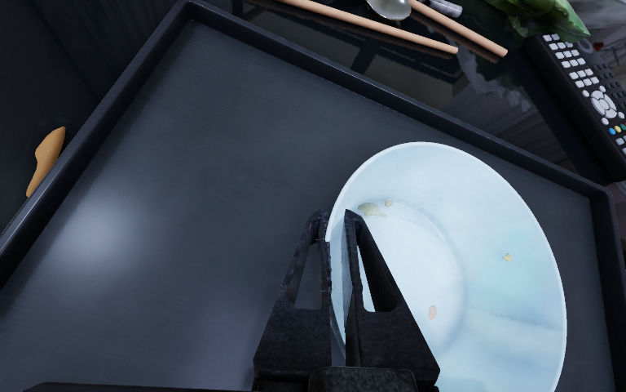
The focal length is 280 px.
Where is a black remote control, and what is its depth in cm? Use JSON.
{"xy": [588, 119], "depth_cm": 26.4}
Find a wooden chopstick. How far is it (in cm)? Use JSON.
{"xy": [322, 9], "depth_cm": 22.4}
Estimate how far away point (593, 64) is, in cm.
29.9
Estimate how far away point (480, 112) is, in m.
0.245
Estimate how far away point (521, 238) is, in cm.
14.2
